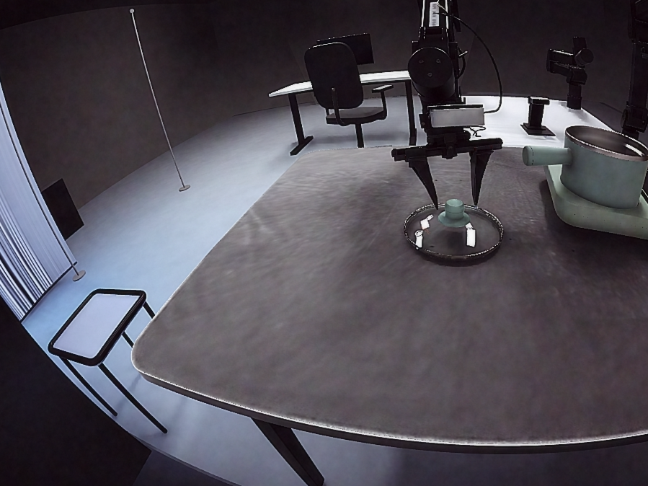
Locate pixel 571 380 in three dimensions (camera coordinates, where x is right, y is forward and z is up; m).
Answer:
(0.243, 0.235, -0.132)

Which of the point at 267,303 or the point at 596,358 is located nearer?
the point at 596,358

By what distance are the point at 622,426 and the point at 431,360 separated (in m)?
0.21

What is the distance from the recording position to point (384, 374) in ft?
0.98

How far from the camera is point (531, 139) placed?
0.79m

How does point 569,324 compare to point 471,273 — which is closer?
point 569,324

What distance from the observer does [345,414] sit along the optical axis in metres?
0.27

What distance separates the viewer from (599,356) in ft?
0.80

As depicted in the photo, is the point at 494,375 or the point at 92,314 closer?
the point at 494,375

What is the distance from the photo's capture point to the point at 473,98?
4.149 feet

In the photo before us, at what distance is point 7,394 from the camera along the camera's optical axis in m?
0.48

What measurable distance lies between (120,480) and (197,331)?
3.149 feet

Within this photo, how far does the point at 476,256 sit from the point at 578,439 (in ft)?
0.89

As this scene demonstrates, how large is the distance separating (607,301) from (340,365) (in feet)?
1.13

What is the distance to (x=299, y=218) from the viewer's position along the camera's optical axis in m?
0.60

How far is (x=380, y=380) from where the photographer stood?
0.29 meters

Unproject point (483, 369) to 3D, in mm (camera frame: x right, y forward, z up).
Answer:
(156, 277, -123)
